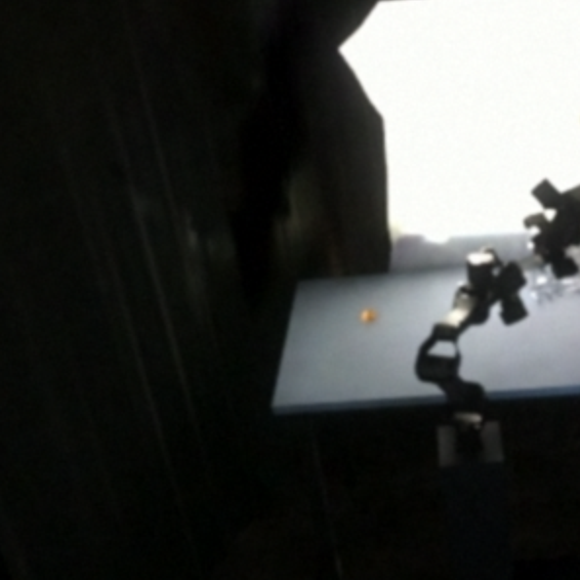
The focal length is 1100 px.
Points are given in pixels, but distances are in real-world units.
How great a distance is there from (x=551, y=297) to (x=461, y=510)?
2.283 feet

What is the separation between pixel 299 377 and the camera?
280.5 centimetres

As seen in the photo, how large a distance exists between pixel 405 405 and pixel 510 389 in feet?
0.84

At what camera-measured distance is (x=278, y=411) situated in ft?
8.95

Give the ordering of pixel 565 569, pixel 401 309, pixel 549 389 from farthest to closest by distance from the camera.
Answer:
pixel 401 309 > pixel 565 569 > pixel 549 389

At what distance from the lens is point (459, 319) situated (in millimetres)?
2276

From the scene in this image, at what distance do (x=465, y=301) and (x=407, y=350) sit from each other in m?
0.47

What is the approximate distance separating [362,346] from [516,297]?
19.38 inches

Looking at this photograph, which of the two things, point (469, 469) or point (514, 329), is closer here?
point (469, 469)

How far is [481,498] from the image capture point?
8.093ft

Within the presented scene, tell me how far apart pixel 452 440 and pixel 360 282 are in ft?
2.56

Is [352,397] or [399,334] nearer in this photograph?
[352,397]

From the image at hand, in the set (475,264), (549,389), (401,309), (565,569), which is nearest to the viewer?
(475,264)

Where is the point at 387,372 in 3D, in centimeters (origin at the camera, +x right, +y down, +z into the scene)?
(24.6, 20.6, 276.2)

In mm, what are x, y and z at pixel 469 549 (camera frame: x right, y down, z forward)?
(419, 605, 2550)

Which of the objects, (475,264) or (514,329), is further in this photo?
(514,329)

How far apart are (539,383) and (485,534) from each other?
38.1 cm

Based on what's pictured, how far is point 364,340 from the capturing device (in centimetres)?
290.1

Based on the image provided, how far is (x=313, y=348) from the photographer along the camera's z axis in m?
2.91

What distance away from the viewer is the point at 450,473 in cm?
243.5

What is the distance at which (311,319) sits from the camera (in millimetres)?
3036

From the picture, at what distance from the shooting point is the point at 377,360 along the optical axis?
2.81 meters

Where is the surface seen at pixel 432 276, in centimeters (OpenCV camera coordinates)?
(40.6, -3.9, 312.3)
